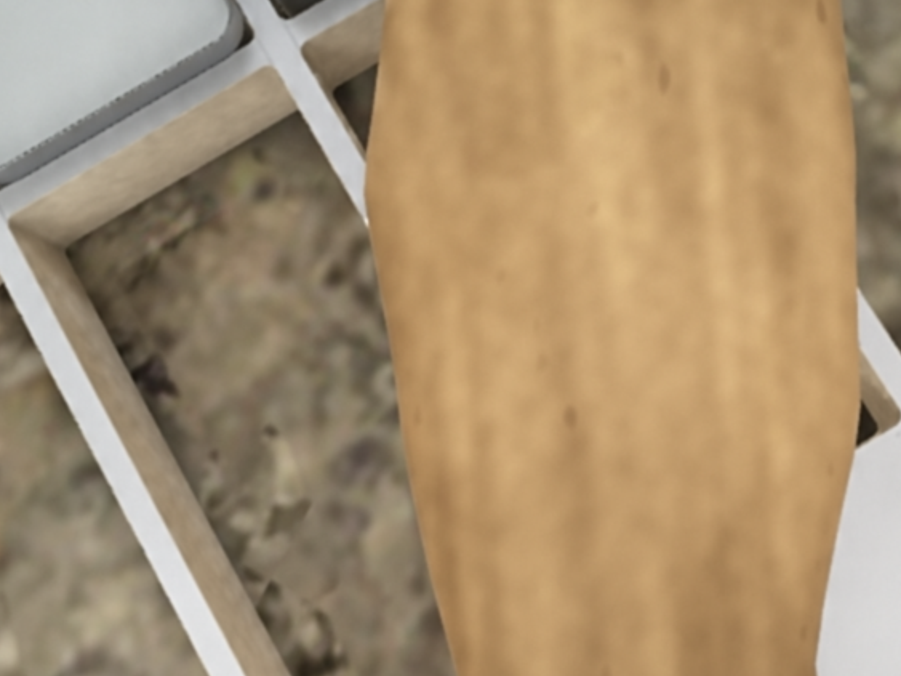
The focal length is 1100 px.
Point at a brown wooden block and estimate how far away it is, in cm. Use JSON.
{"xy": [636, 531], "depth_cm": 9.8}
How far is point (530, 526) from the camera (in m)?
0.099
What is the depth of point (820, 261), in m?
0.103
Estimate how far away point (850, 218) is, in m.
0.106
